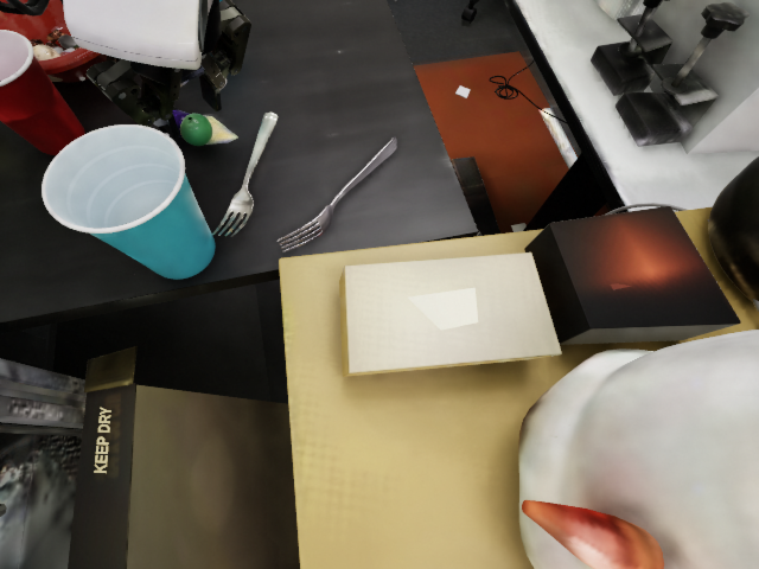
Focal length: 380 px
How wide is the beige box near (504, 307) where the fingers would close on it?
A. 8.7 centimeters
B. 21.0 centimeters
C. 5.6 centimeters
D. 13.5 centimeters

A

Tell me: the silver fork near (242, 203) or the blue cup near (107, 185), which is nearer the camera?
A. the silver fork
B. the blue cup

B

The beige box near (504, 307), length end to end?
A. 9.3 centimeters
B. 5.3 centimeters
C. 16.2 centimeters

C

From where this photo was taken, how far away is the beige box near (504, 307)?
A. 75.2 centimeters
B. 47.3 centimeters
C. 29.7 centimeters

C

